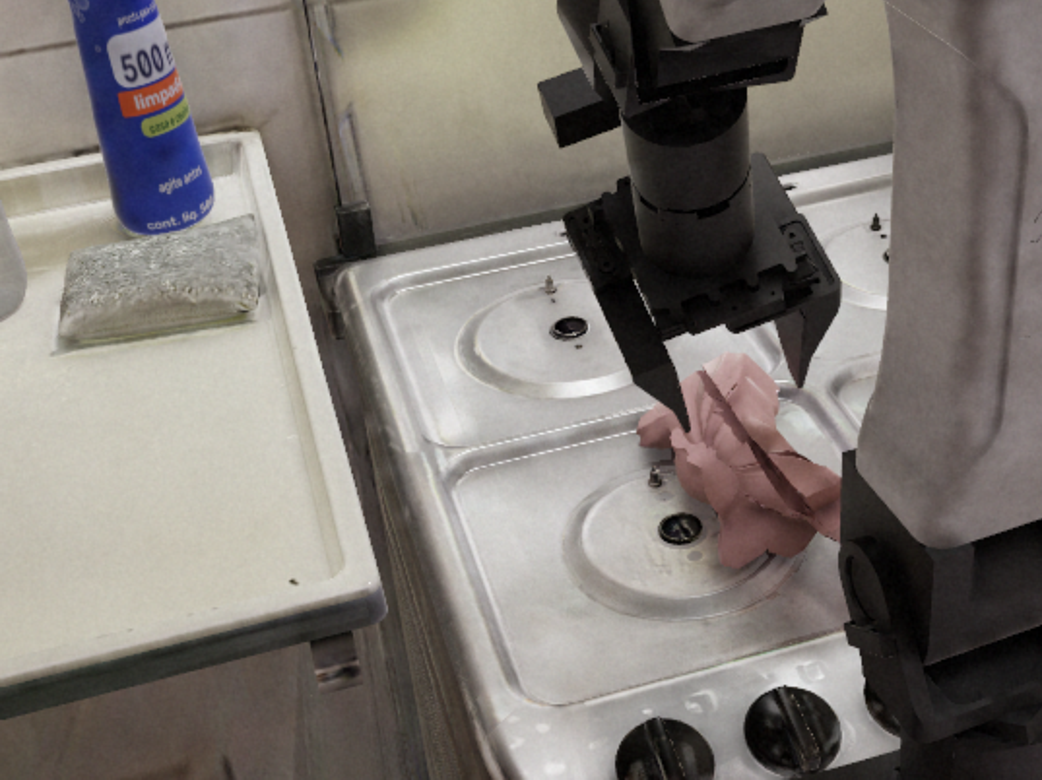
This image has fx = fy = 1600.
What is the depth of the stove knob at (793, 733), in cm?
73.3
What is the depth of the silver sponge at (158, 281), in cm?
93.7
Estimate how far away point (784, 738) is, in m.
0.742
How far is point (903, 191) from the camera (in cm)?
48.8
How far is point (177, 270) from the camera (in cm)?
96.1
